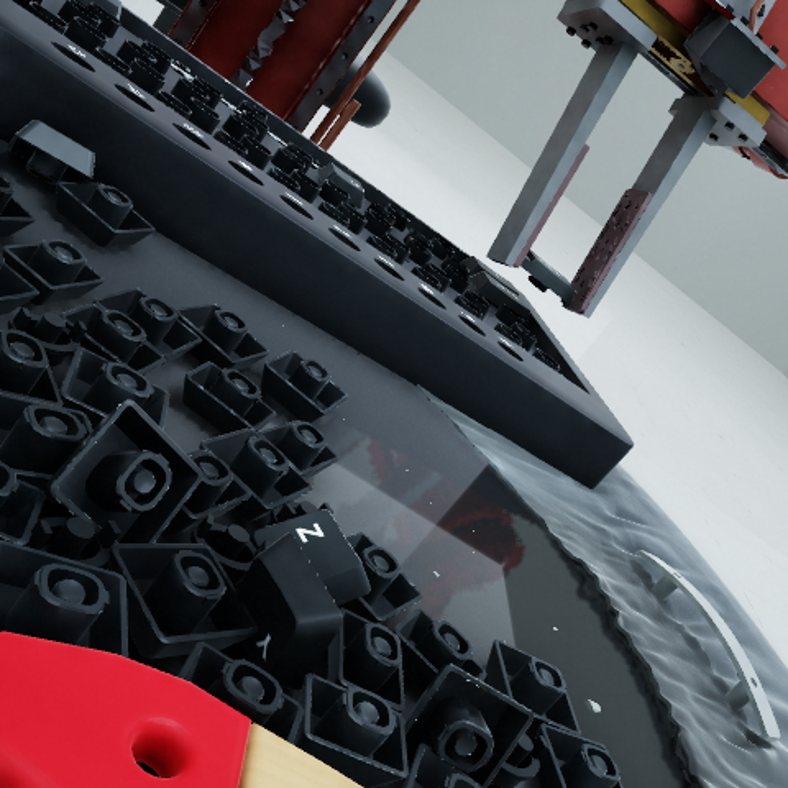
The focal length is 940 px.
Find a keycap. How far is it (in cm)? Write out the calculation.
Location: (151, 493)
Opposite edges: (83, 440), (172, 518)
Size in pixels = √((172 − 83)² + (518 − 440)²) = 118 px
Physical size ≈ 1.8 cm
Depth = focal length × physical size / size in pixels = 940 × 1.8 / 118 = 14.3 cm
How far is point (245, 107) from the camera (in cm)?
35.5
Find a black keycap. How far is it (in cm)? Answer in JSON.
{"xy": [560, 286], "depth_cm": 37.5}
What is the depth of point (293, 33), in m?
0.87
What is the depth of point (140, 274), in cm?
22.1
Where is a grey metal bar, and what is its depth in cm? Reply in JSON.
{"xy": [739, 695], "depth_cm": 25.1}
